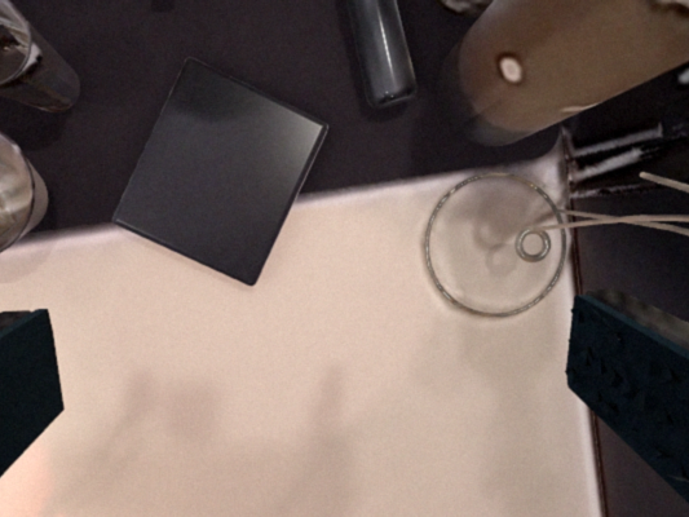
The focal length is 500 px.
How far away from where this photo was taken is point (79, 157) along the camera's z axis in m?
0.284

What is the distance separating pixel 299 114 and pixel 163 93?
3.23 inches

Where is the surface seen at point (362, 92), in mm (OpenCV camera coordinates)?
(10, -99, 300)

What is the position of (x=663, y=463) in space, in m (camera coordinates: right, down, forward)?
(0.044, 0.028, 0.071)

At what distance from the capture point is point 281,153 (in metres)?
0.279

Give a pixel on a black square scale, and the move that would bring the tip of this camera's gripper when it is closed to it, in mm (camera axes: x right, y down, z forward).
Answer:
[232,144], offset (-56, -80, 183)

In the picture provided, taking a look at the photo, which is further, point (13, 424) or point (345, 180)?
point (345, 180)

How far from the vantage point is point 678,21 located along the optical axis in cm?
14.8

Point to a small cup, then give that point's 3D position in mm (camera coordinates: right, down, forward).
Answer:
(1, 36), at (-170, -110, 242)

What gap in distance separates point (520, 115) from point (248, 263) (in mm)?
158

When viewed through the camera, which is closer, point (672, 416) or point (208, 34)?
point (672, 416)

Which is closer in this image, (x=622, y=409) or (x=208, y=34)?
(x=622, y=409)

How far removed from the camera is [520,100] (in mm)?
226

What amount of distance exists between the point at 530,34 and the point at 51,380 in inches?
7.55

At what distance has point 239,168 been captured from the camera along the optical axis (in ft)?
0.908

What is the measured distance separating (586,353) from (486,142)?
0.228 metres

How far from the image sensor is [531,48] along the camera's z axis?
7.66 inches

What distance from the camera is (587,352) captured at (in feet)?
0.288

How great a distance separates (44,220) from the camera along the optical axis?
0.929 feet
